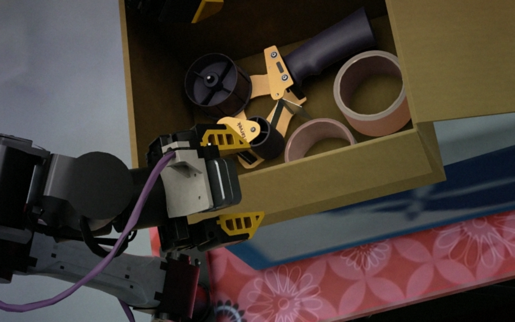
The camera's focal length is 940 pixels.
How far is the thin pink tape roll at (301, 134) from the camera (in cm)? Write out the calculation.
True size ≈ 7.5 cm
Edge pixels: (286, 144), (347, 128)
Size in the image = √((347 - 286)² + (144 - 128)²) = 63 px
Depth = focal length · true size / size in the image = 940 · 7.5 / 63 = 111.9 cm
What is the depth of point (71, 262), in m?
1.096
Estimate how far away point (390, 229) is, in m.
1.240
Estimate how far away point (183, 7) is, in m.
1.015
